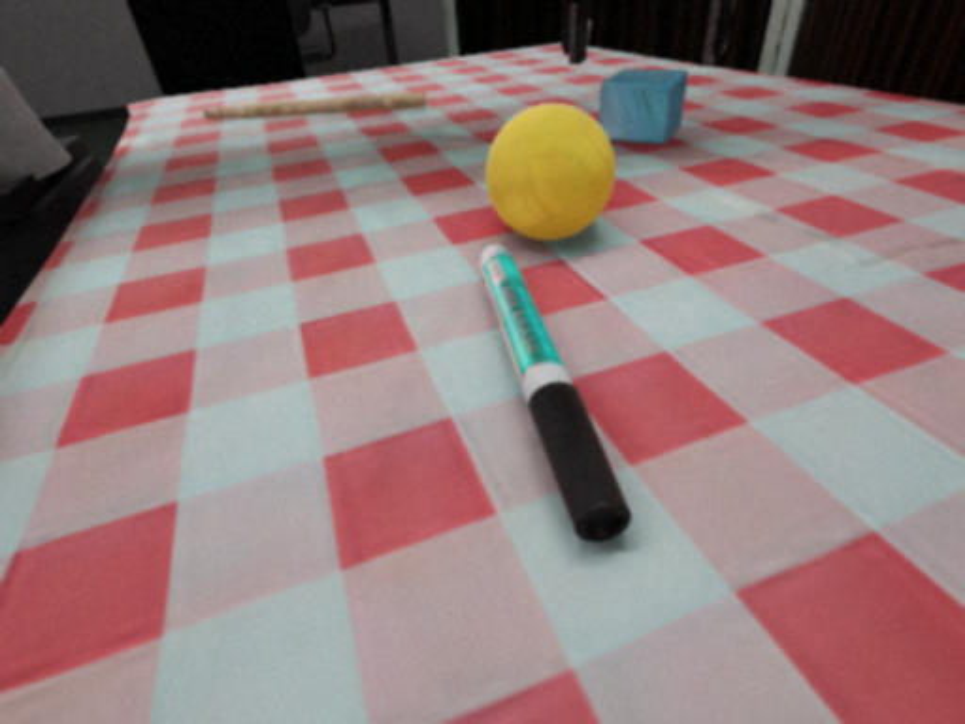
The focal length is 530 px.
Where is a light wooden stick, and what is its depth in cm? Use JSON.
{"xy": [311, 108], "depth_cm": 54.1}
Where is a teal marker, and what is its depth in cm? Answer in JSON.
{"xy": [528, 327], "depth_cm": 18.0}
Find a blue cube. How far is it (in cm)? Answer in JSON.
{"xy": [660, 97], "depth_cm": 36.5}
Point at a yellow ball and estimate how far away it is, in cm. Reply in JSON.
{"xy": [553, 193], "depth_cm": 23.5}
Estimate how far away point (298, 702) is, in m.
0.11
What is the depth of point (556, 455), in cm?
13.7
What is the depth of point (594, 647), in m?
0.11
